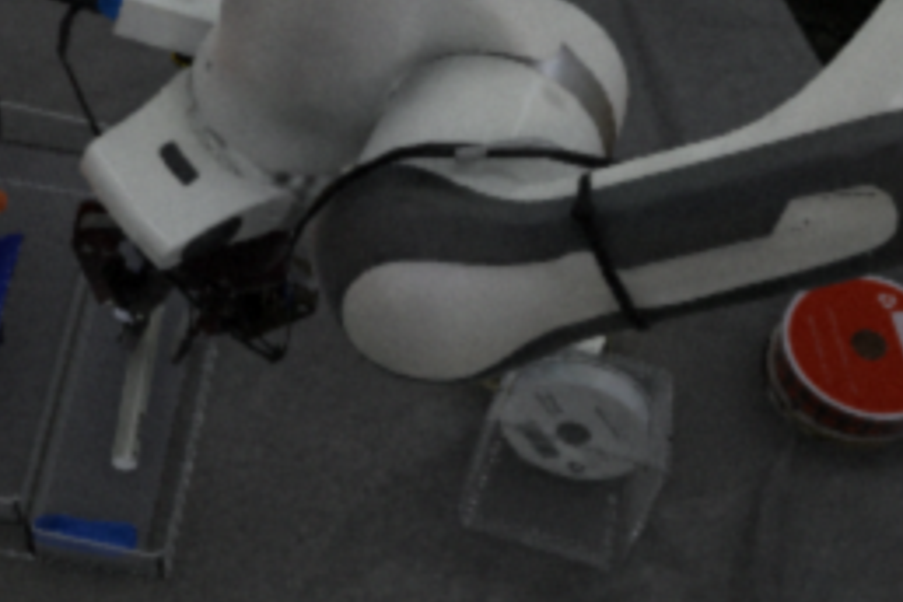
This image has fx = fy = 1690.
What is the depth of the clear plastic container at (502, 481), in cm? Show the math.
Real size ≈ 11.7 cm
Opposite edges: (545, 549), (604, 350)
Apparent size = sqrt((604 - 545)^2 + (549 - 350)^2) = 208 px
Distance from the camera = focal length * real size / apparent size = 1690 * 11.7 / 208 = 95.1 cm
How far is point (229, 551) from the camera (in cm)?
93.6
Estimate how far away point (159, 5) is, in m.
0.815
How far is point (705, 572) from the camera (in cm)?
94.0
